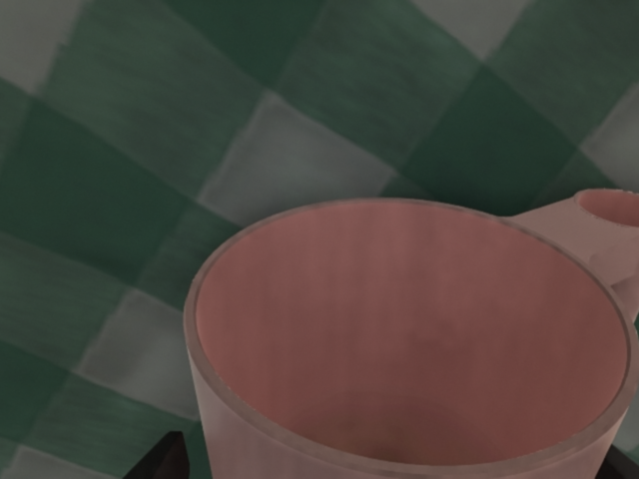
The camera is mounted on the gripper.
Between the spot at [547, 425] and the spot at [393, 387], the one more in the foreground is the spot at [547, 425].
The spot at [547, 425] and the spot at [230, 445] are 0.073 metres apart.
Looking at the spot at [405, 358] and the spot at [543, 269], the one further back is the spot at [405, 358].
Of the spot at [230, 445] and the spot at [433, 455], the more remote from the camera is the spot at [433, 455].
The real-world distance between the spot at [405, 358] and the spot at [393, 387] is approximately 0.012 metres.
